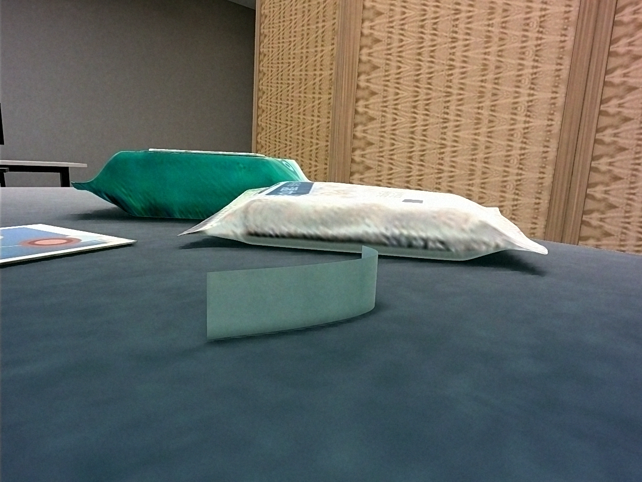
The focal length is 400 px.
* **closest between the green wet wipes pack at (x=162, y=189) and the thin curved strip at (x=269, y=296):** the thin curved strip
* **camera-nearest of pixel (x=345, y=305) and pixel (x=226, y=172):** pixel (x=345, y=305)
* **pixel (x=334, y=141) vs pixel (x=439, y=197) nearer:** pixel (x=439, y=197)
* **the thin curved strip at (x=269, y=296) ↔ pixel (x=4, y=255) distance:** 6 in
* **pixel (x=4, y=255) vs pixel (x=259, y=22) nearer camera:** pixel (x=4, y=255)
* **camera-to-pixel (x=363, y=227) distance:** 9 in
